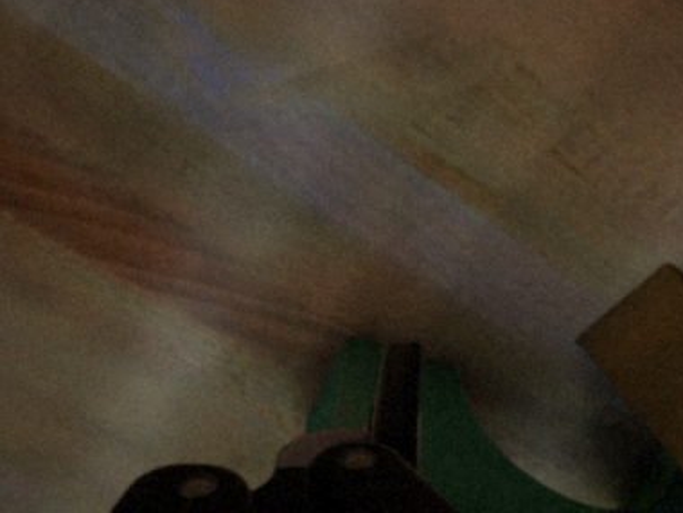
To be in line with the spot at pixel (53, 233), the fingertips should slide 0.14 meters left.
Centering the claw on the spot at pixel (67, 164) means moving it 0.13 meters left and 0.02 meters up.
The gripper's remaining advance to be level with the spot at pixel (67, 164) is 0.09 meters.
To be level with the spot at pixel (53, 233), the gripper must still advance 0.09 meters.
